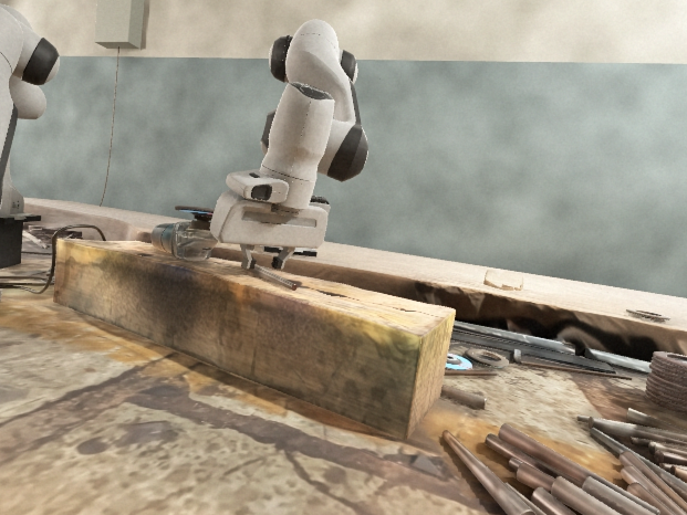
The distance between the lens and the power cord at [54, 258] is 0.78 m.
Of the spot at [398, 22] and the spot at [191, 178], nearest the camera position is the spot at [398, 22].
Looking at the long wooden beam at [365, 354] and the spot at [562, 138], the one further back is the spot at [562, 138].
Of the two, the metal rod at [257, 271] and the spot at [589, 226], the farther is the spot at [589, 226].
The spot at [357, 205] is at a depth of 2.08 m.
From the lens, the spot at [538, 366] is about 0.81 m away.
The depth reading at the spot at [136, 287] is 0.69 m.
